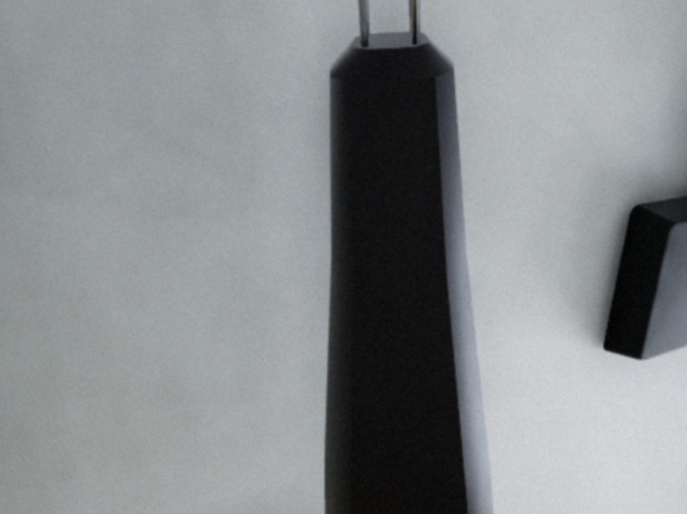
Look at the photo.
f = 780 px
closer to camera (the removed black keycap seen at 658,296 vs the dark handled utensil seen at 400,381): The dark handled utensil
farther one between pixel 472,252 and pixel 112,101: Pixel 472,252
camera depth of pixel 68,424: 0.087 meters
pixel 660,345/pixel 76,511 farther from lens: Pixel 660,345
the dark handled utensil seen at 400,381 distance from the removed black keycap seen at 658,296: 0.079 meters
farther from viewpoint pixel 231,172 vs pixel 367,472: Pixel 231,172
straight-line distance pixel 112,101 to pixel 367,472: 0.044 meters
straight-line distance pixel 231,172 to pixel 660,345: 0.085 meters
